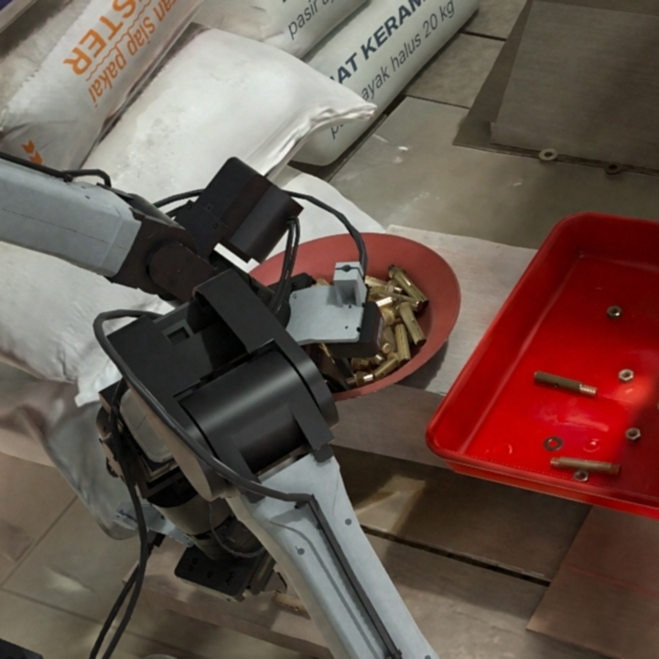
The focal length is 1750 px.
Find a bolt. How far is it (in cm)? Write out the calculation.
Location: (572, 463)
Opposite edges: (550, 461), (621, 470)
Apparent size = √((621 − 550)² + (470 − 461)²) = 72 px
True size ≈ 6.1 cm
Depth = focal length × true size / apparent size = 1750 × 6.1 / 72 = 148.3 cm
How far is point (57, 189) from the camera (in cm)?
125.0
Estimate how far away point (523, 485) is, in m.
1.433
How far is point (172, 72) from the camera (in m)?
1.662
